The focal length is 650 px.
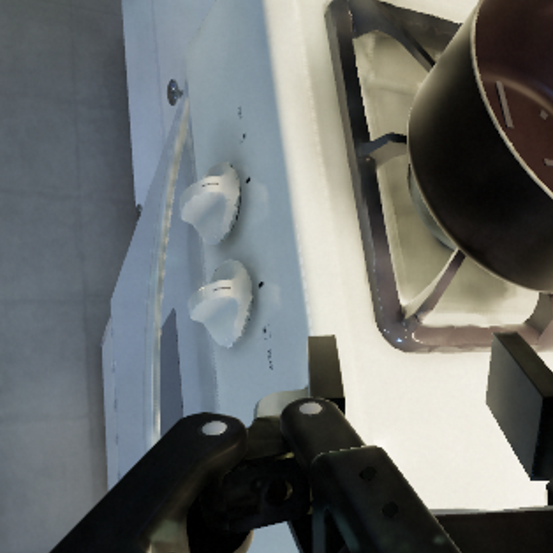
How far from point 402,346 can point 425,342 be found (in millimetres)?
14

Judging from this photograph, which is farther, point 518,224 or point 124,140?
point 124,140

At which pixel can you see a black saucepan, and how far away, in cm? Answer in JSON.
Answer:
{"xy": [497, 219], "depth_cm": 35.1}

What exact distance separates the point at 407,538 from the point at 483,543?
0.051 feet

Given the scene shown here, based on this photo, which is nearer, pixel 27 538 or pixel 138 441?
pixel 138 441

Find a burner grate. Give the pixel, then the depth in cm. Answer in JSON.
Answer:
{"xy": [550, 337], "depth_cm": 40.9}

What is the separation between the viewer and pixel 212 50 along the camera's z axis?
51.0 cm

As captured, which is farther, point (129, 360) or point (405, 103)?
point (129, 360)

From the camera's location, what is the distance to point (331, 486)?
9.3cm

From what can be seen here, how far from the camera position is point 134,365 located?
807mm

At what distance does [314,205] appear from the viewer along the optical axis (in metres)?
0.392

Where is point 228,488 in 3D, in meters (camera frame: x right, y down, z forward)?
(-0.009, 0.039, 0.115)

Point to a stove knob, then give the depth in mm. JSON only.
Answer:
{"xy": [215, 205], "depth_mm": 446}

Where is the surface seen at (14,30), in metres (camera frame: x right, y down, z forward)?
(-0.537, -0.501, 1.474)

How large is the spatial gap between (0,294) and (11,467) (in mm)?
315

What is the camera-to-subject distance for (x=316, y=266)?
0.374 meters

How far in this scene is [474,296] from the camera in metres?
0.455

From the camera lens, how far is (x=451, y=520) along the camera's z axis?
0.093 metres

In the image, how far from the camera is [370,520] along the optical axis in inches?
3.29

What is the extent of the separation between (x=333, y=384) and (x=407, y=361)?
0.251 m
